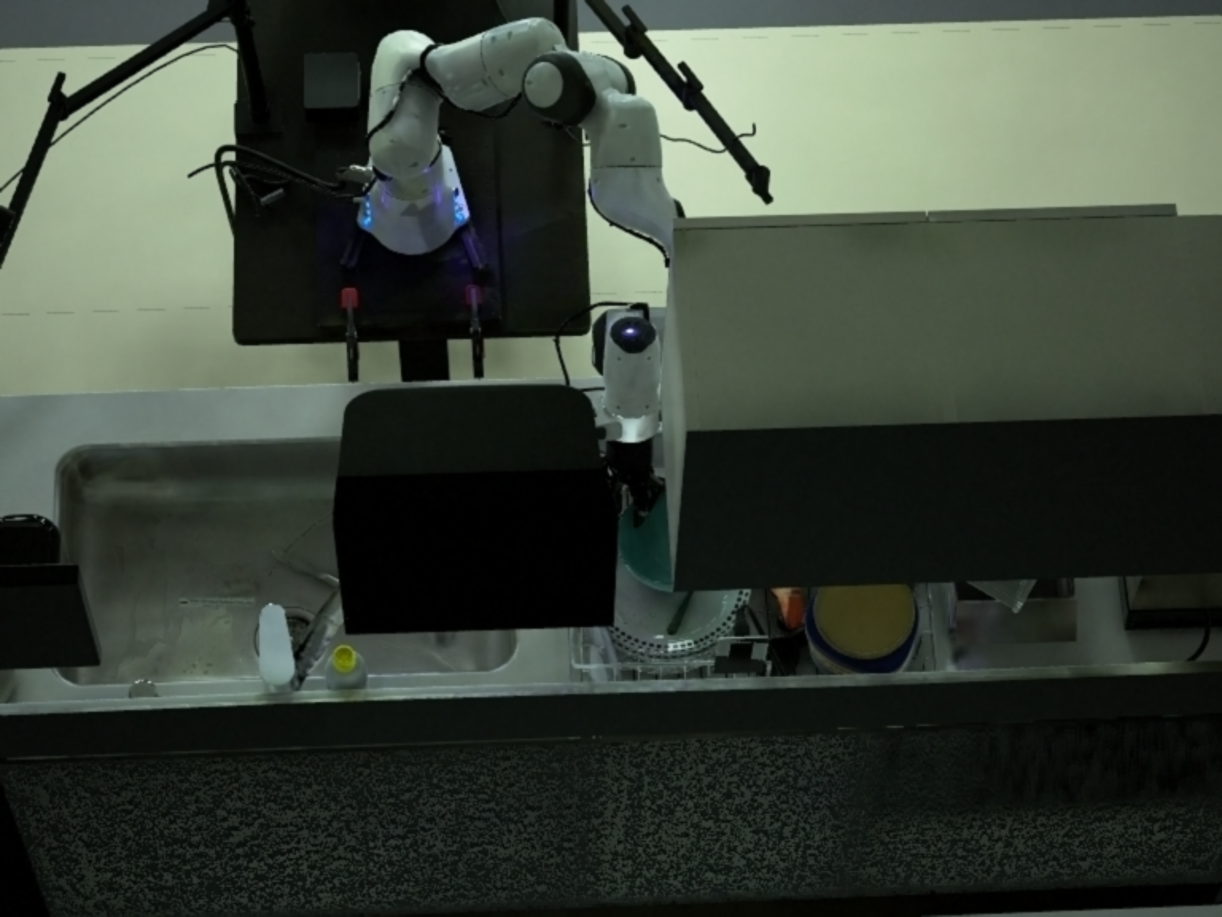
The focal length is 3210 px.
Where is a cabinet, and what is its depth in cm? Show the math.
Position in the image: (912, 217)
Edge pixels: (671, 224), (925, 216)
Size in the image = sqrt((925 - 671)^2 + (224 - 216)^2) = 254 px
Real size: about 34.1 cm
Depth = focal length * real size / size in the image = 3210 * 34.1 / 254 = 430.9 cm
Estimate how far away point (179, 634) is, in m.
5.17
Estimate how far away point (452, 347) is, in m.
6.27
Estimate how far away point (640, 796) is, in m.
5.18
